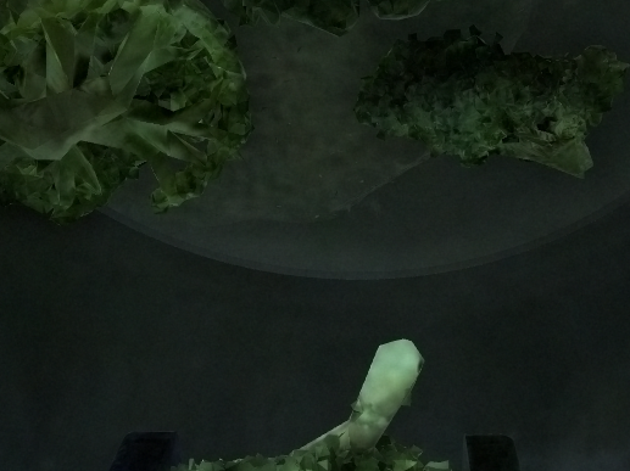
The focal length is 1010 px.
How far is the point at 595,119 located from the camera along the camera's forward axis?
203mm

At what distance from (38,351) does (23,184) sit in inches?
1.49

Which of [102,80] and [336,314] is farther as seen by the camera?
[336,314]

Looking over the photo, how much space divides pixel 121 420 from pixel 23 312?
3.2cm

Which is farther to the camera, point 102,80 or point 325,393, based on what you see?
point 325,393

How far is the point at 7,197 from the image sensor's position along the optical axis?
0.698 ft

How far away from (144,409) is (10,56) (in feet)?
0.277

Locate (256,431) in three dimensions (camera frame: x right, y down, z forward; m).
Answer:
(-0.013, 0.045, 0.239)

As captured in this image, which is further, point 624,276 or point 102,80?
point 624,276

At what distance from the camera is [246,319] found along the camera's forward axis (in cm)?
25.9

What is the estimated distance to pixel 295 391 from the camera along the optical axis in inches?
9.76

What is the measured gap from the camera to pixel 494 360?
24.4 cm

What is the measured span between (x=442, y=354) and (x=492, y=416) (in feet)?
0.074

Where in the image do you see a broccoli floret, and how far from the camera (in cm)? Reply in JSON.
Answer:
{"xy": [453, 78], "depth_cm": 19.4}

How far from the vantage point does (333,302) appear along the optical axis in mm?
263

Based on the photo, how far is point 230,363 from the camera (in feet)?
0.820

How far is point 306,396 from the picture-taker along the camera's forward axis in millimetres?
247

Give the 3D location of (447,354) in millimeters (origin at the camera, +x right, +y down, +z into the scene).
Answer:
(33, 29, 250)
